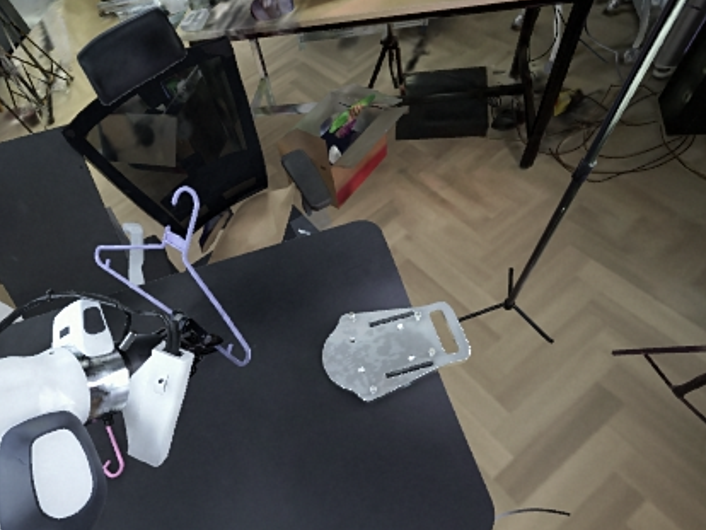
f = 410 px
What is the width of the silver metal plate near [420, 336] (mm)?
That'd be about 162 millimetres.

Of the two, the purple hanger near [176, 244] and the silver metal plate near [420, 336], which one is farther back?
The silver metal plate is further away.

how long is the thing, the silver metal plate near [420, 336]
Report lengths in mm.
Roughly 281 millimetres at its longest.

